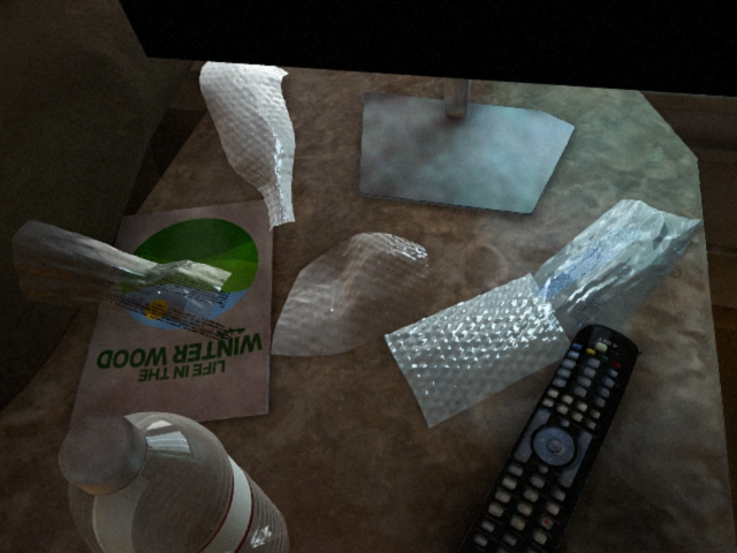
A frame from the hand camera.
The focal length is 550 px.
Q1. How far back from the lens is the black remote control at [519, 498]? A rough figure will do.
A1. 35 cm

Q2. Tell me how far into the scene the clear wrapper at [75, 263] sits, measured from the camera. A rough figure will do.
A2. 42 cm

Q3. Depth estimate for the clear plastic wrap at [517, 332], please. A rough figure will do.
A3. 42 cm

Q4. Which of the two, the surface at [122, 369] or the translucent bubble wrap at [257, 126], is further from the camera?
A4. the translucent bubble wrap at [257, 126]

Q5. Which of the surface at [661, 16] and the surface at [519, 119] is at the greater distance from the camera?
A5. the surface at [519, 119]

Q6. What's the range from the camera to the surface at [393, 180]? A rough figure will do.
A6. 56 cm

